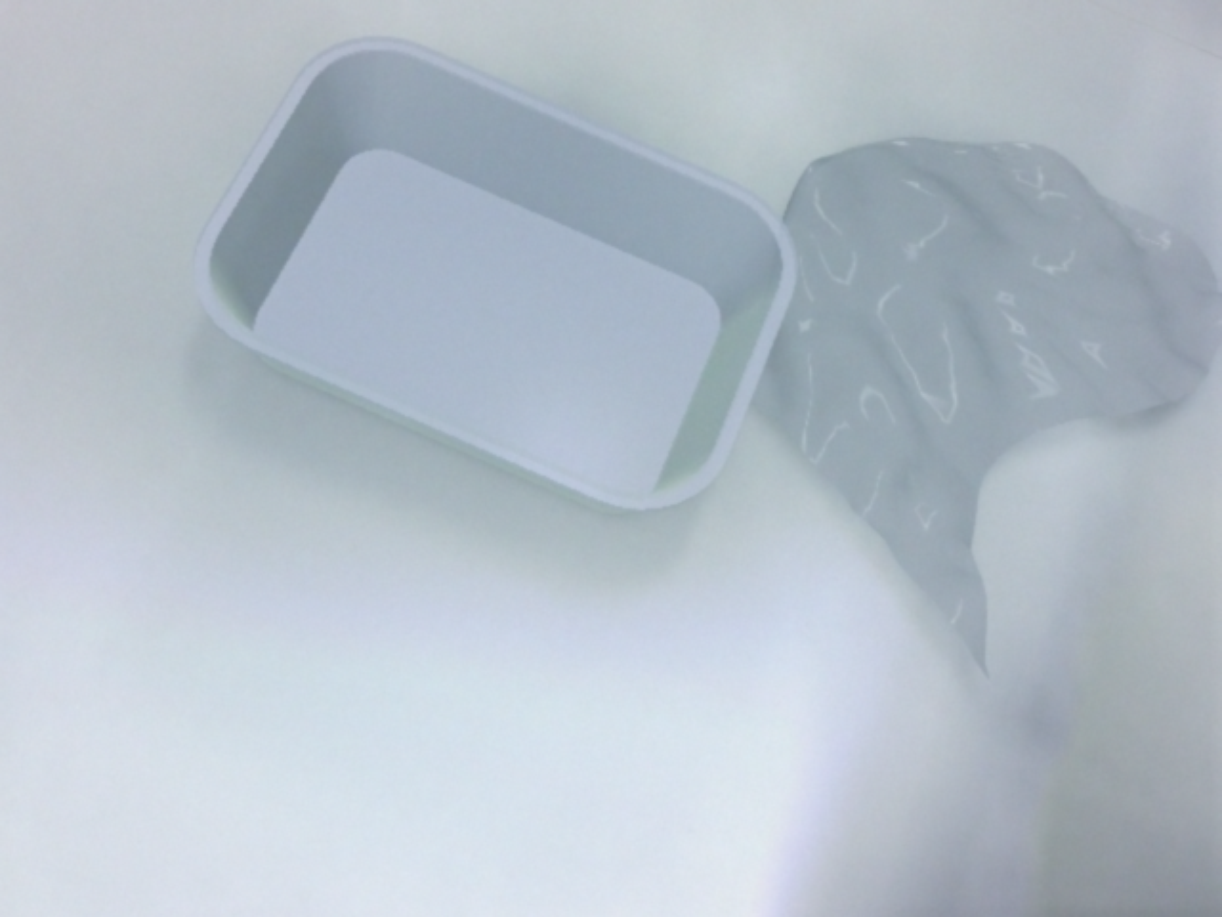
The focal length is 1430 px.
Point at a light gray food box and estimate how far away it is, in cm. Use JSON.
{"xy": [537, 245], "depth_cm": 48.8}
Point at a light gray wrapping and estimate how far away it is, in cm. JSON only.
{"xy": [1024, 304], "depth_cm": 49.8}
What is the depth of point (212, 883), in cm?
40.1
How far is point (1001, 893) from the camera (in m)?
0.436
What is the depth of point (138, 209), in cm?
47.3
